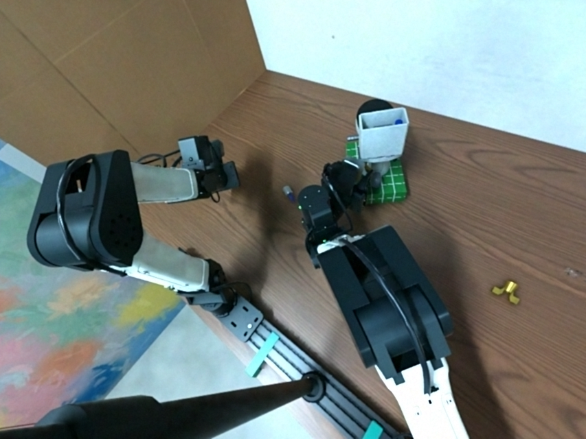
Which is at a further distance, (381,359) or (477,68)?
(477,68)

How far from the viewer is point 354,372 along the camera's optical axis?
1.748 ft

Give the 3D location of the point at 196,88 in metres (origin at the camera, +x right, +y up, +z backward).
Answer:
(-0.336, 0.455, -0.913)

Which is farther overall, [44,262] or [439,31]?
[439,31]

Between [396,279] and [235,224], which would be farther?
[235,224]

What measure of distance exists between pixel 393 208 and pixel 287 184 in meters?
0.299

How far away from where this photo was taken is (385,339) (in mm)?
259

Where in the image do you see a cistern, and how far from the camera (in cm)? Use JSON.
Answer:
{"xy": [389, 129], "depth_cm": 50.1}

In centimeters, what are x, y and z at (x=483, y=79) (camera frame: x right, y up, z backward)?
(45.5, 33.6, -67.5)

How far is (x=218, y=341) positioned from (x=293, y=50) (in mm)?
1329

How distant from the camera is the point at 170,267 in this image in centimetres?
39.6

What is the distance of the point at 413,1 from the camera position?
636mm

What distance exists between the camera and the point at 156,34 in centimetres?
74.4

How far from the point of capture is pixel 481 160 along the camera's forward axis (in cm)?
70.9

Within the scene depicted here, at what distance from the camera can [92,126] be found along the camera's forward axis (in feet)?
2.375

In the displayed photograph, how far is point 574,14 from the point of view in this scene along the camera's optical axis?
50.9cm

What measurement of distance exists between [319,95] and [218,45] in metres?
0.381

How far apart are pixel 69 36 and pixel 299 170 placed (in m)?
0.650
